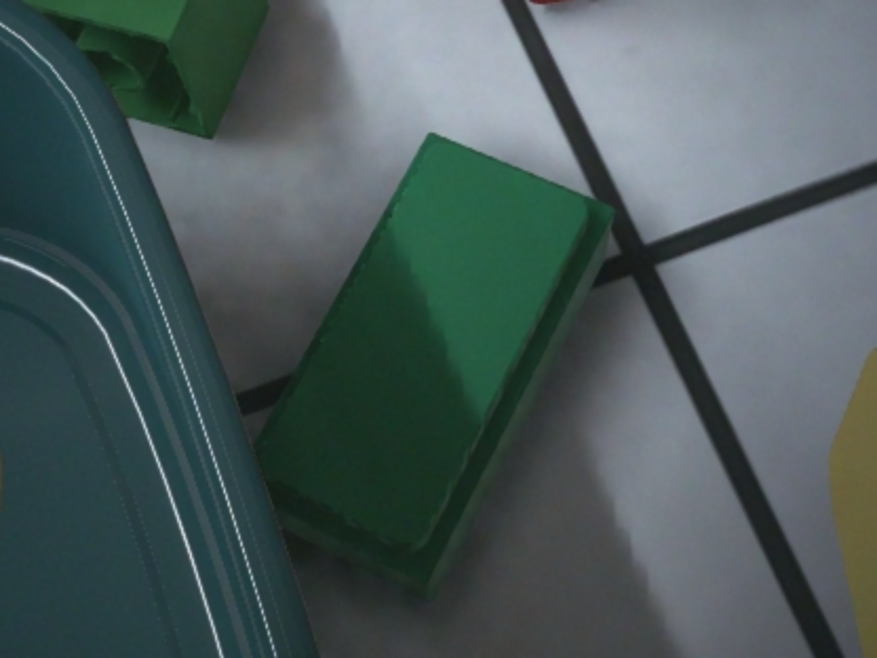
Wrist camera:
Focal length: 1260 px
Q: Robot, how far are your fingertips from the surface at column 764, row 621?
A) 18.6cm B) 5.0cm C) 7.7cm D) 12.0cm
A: D
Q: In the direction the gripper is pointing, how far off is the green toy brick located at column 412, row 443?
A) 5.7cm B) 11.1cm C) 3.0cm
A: A
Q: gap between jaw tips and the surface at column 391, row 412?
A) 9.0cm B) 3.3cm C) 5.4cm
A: A
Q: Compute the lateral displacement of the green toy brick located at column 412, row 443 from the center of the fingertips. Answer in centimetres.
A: 0.6cm right.
